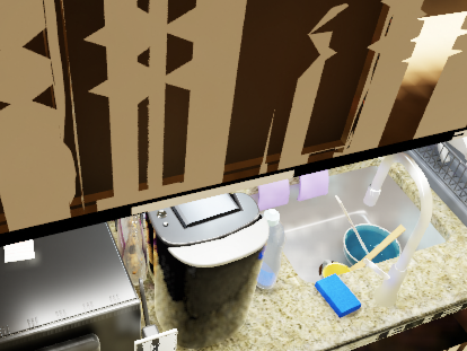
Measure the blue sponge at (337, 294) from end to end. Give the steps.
Actual size ≈ 10.5 cm
Endpoints: (324, 277), (351, 312)
Apparent size = √((351 - 324)² + (312 - 277)²) = 44 px
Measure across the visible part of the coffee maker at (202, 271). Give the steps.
Actual size ≈ 22.3 cm
Endpoints: (153, 279), (261, 263)
Apparent size = √((261 - 153)² + (279 - 263)²) = 109 px
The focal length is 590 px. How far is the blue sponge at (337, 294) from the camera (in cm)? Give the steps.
Distance = focal length × actual size / apparent size = 590 × 10.5 / 44 = 140.8 cm
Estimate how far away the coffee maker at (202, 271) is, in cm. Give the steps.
Distance = focal length × actual size / apparent size = 590 × 22.3 / 109 = 120.7 cm
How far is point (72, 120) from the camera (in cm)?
60.8
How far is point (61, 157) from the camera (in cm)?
62.1
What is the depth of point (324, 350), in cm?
131.3
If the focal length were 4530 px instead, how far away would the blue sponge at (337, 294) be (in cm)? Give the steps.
Distance = focal length × actual size / apparent size = 4530 × 10.5 / 44 = 1081.0 cm
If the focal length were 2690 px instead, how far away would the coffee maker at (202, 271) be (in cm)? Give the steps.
Distance = focal length × actual size / apparent size = 2690 × 22.3 / 109 = 550.3 cm
